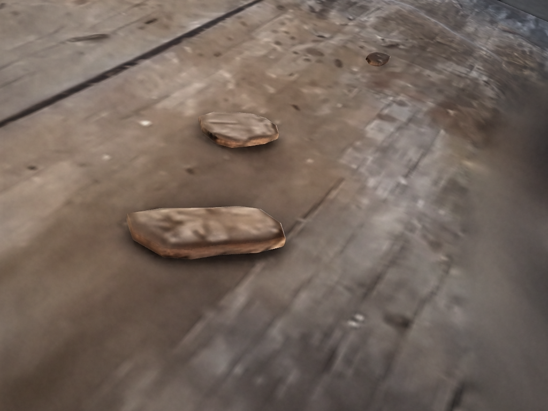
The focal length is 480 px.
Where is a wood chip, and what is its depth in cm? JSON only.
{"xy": [200, 226], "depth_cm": 14.0}
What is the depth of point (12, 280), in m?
0.123
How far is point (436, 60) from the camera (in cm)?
25.5
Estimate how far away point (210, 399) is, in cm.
11.1
